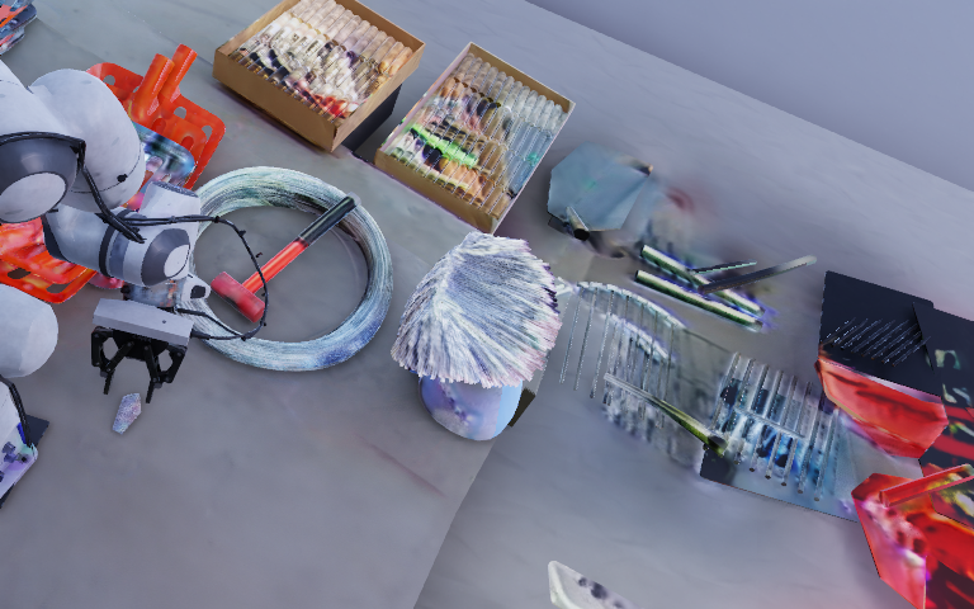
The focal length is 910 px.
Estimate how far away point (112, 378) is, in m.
1.421
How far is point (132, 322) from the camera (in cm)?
129.1
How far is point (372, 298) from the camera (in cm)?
170.6
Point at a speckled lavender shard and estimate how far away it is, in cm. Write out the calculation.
Location: (131, 401)
Edges: (121, 433), (135, 393)
Span in pixels = √((135 − 121)² + (433 − 393)²) = 42 px
True span ≈ 7.1 cm
Distance = focal length × true span / span in pixels = 910 × 7.1 / 42 = 153.8 cm
